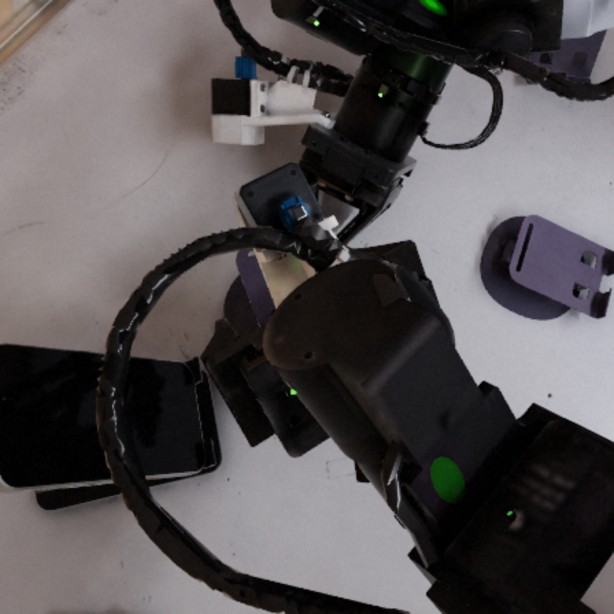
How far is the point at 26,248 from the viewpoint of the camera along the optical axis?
0.578 metres

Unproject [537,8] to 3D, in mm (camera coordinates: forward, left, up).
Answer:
(414, -132, 171)

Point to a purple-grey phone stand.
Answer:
(520, 280)

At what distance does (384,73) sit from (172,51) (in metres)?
0.208

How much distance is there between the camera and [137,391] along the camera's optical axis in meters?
0.464

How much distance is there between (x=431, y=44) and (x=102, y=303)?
0.962 ft

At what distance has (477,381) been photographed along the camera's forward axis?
1.826ft

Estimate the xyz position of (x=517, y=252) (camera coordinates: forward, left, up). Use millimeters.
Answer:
(550, -157, 40)

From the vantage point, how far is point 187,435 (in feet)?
1.601

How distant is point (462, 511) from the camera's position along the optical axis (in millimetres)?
294

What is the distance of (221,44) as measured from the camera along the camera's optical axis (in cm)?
62.9

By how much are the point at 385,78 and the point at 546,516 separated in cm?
32.0

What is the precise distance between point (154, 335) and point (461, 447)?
0.324 meters

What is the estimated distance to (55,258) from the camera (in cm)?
57.7

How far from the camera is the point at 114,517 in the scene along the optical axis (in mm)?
530
